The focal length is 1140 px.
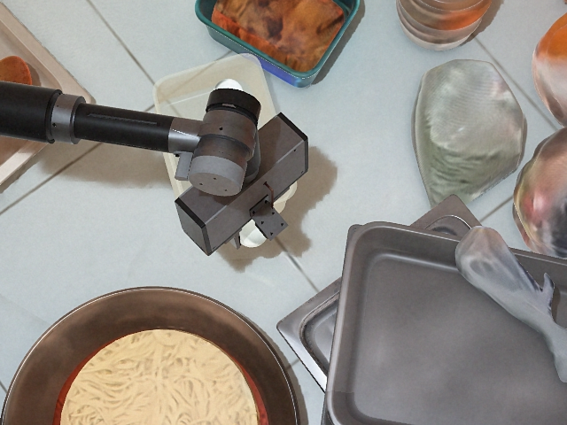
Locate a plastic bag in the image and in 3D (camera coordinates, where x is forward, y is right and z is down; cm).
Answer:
(484,255), at (137.5, 24.3, 5.2)

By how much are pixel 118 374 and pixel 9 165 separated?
0.319 metres

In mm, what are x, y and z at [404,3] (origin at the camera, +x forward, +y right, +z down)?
(1484, 158, -274)

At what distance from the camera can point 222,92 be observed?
1063 mm

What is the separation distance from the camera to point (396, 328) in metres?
1.406

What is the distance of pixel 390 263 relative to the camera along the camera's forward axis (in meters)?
1.441

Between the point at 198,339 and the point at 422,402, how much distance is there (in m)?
0.289

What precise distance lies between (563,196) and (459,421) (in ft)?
0.988

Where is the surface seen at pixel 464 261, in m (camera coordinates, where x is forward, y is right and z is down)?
(1.397, 0.223, 0.060)

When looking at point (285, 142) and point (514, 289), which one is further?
point (514, 289)

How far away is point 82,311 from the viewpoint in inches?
55.97

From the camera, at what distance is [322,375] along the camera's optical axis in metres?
1.423

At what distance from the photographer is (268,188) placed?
3.988 ft

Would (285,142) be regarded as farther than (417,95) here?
No

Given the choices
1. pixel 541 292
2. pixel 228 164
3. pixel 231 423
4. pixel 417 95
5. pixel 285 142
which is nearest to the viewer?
pixel 228 164

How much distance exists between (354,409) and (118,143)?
0.484 meters

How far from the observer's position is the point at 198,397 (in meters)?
1.413

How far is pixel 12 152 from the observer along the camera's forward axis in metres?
1.557
